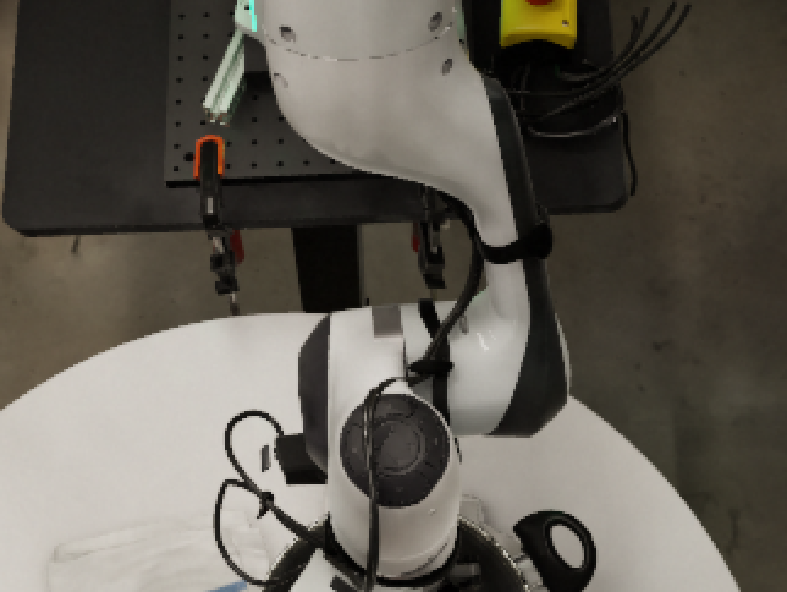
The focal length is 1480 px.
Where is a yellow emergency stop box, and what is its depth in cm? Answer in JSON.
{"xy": [521, 23], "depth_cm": 139.1}
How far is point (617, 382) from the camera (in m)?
2.217
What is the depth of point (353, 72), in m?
0.815
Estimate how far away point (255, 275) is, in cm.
232.6
